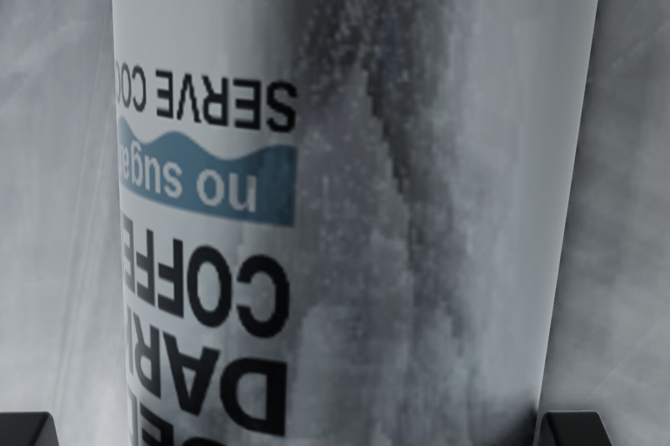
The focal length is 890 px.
[INFO] end effector lateral offset to point [654, 186]: right: 51 millimeters
[INFO] required lateral move for point [9, 4]: left
[INFO] distance camera to point [654, 186]: 127 millimeters
